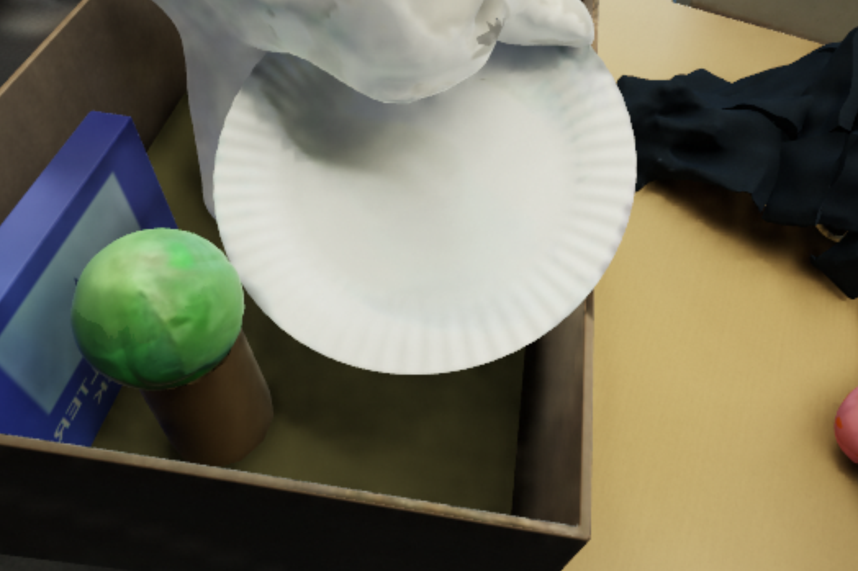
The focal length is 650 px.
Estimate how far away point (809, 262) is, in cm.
69.1
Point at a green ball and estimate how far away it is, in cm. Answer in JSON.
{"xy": [151, 321], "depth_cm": 28.7}
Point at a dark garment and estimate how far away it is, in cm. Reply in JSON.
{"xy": [793, 126], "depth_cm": 65.1}
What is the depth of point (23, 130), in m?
0.430
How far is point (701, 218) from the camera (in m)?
0.723
